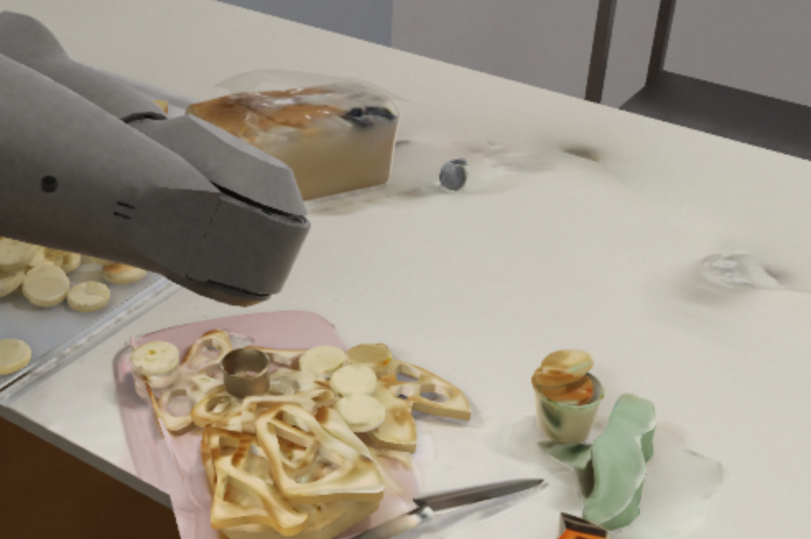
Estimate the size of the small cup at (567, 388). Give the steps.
Physical span ≈ 9.6 cm
Edge pixels: (563, 350), (575, 443)
Span in the image = sqrt((575 - 563)^2 + (443 - 350)^2) = 94 px
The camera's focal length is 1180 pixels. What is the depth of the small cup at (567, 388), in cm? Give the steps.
Distance = focal length * physical span / span in the image = 1180 * 9.6 / 94 = 120.5 cm
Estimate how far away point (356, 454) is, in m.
1.105
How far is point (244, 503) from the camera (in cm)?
109.8
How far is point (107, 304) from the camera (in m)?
1.405
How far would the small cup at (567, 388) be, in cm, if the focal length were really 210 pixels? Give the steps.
Distance = focal length * physical span / span in the image = 210 * 9.6 / 94 = 21.4 cm
